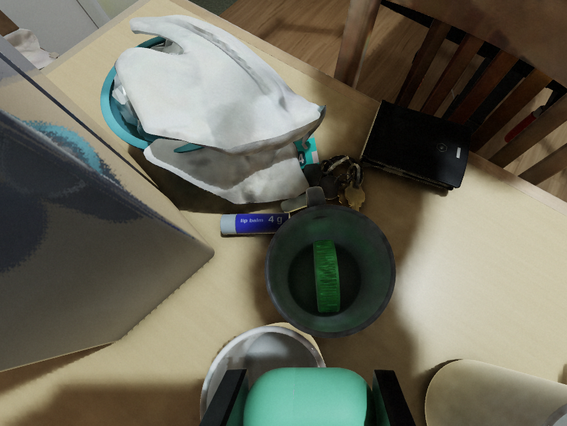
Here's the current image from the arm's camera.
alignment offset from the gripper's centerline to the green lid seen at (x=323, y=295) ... right by 7 millimeters / down by 13 millimeters
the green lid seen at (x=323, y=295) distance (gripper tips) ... 104 millimeters
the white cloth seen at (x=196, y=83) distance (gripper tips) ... 201 millimeters
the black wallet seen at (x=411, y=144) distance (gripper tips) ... 258 millimeters
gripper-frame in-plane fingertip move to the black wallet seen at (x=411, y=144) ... right by 105 millimeters / up by 112 millimeters
